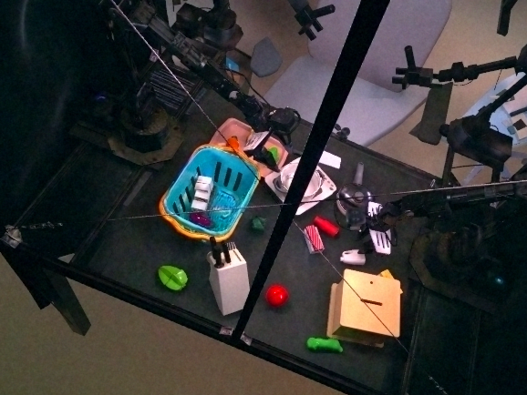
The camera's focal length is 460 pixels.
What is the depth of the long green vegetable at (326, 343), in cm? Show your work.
Physical span ≈ 8.2 cm
Endpoints: (307, 342), (339, 345)
Span in pixels = √((339 - 307)² + (345 - 342)²) = 32 px
Depth = focal length × physical span / span in pixels = 460 × 8.2 / 32 = 117.9 cm
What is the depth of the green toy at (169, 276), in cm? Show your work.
Physical span ≈ 7.1 cm
Endpoints: (158, 273), (185, 282)
Span in pixels = √((185 - 158)² + (282 - 273)²) = 28 px
Depth = focal length × physical span / span in pixels = 460 × 7.1 / 28 = 116.6 cm
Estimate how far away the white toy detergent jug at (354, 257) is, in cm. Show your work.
Physical span ≈ 6.5 cm
Endpoints: (341, 257), (364, 257)
Span in pixels = 364 - 341 = 23 px
Depth = focal length × physical span / span in pixels = 460 × 6.5 / 23 = 130.0 cm
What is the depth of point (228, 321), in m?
1.149
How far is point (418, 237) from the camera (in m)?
1.367
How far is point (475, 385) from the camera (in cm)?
118.8
